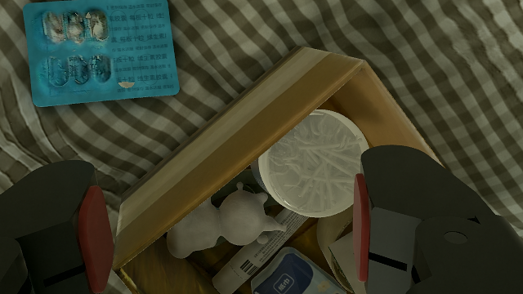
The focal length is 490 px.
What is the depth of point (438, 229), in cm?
13.7
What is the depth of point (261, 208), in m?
0.344
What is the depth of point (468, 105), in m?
0.368
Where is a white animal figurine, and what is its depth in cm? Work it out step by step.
Location: (240, 227)
Endpoints: (172, 254), (262, 206)
Size in pixels = sqrt((262 - 172)^2 + (254 - 206)^2) = 102 px
True size ≈ 7.1 cm
Depth = focal length * true size / size in pixels = 490 * 7.1 / 102 = 34.1 cm
